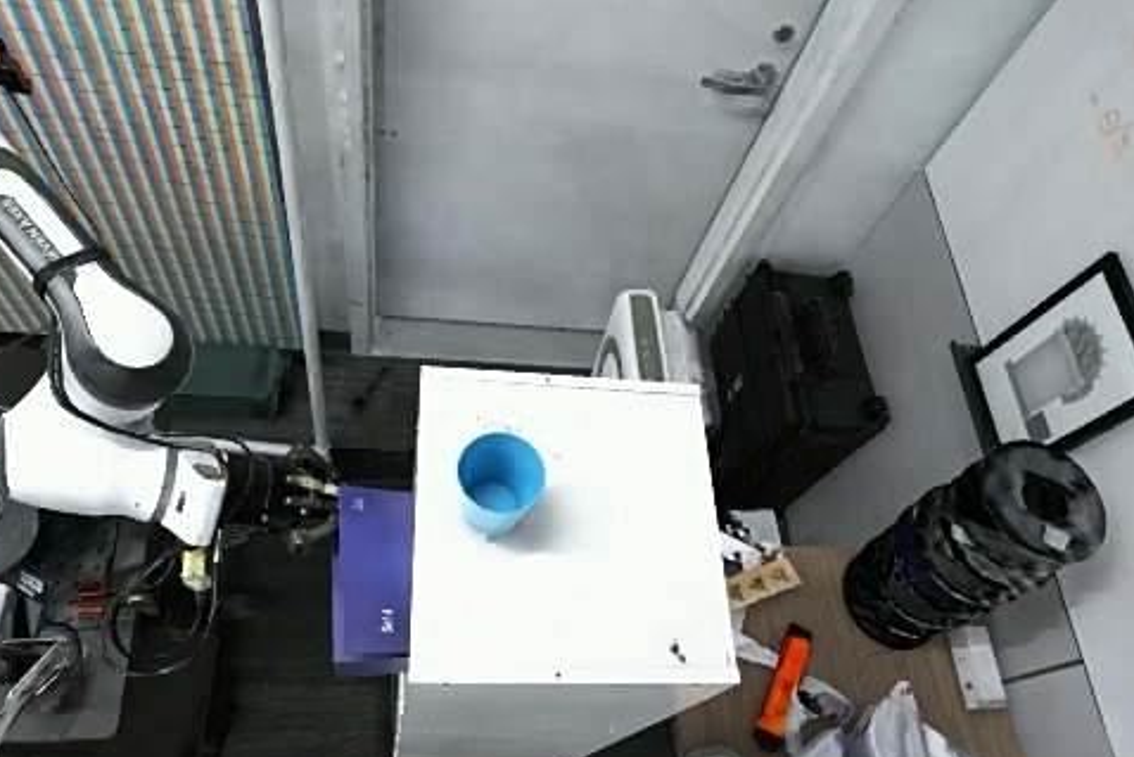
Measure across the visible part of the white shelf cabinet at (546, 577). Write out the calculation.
Actual size ≈ 29.4 cm
Edges: (413, 569), (725, 590)
Size in pixels = sqrt((725 - 413)^2 + (590 - 569)^2) = 313 px
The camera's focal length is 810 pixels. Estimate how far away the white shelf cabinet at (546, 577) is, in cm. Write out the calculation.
Depth = focal length * actual size / size in pixels = 810 * 29.4 / 313 = 76.1 cm
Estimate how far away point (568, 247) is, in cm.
222.5
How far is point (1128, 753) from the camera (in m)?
1.25
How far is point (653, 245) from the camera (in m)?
2.23
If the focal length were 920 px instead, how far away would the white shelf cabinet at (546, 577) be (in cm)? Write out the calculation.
Depth = focal length * actual size / size in pixels = 920 * 29.4 / 313 = 86.4 cm
